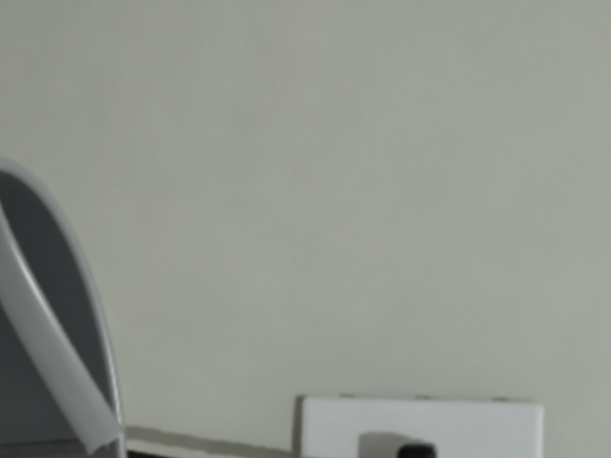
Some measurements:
what depth is pixel [127, 146] at
A) 1.178m B) 0.774m C) 1.794m D) 2.731m

B

How far is pixel [406, 134] away from pixel [127, 146]?
A) 0.135m B) 0.215m

A

How far back from the lens is pixel [300, 266]?
A) 0.201m B) 0.758m C) 0.487m D) 0.313m

B

